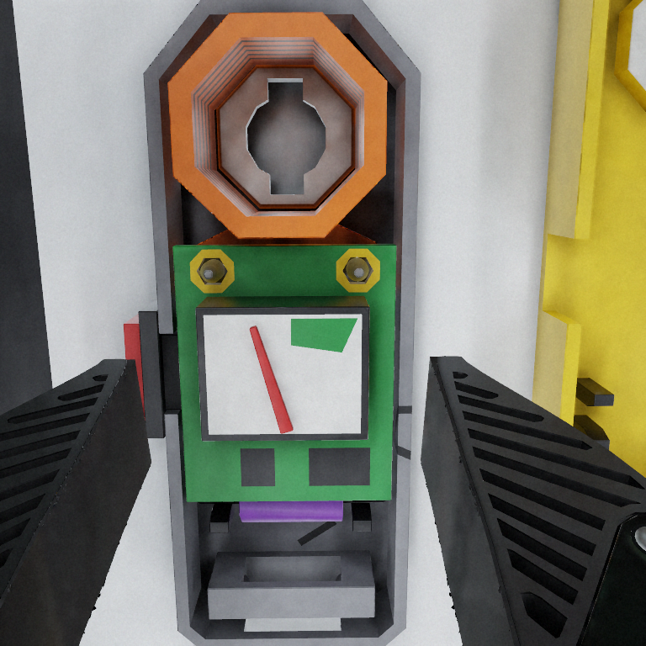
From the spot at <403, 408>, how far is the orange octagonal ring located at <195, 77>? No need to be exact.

Approximately 10 centimetres.

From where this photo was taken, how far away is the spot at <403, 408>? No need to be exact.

Approximately 18 centimetres.

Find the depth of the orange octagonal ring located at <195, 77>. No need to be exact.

Approximately 15 centimetres.

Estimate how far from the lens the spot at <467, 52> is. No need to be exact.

Approximately 18 centimetres.

